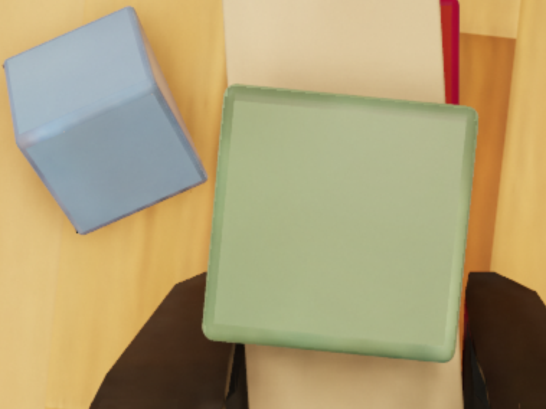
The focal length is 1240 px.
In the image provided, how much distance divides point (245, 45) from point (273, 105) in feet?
0.102

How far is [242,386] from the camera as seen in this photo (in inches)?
6.60

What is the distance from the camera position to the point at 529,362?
0.531ft

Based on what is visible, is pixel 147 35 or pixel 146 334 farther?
pixel 147 35

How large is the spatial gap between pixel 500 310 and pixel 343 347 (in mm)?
45

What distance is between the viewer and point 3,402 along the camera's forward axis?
0.264 m

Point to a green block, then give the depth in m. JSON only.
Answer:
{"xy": [327, 226], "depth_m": 0.138}

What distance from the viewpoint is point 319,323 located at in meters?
0.138

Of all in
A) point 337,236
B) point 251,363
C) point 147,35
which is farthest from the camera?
point 147,35

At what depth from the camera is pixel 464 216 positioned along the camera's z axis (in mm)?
137

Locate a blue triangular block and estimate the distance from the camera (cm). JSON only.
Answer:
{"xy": [121, 141], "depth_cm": 24.8}

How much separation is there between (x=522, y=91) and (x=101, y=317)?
100 millimetres

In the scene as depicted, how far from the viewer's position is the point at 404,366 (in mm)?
166

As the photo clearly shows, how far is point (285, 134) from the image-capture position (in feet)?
0.455

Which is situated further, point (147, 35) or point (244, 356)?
point (147, 35)

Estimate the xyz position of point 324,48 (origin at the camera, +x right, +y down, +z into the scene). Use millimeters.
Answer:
(7, -21, 167)

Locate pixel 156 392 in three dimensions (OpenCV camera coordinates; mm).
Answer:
(-15, 24, 157)

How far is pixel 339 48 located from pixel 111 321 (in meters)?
0.114

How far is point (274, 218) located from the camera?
0.455ft
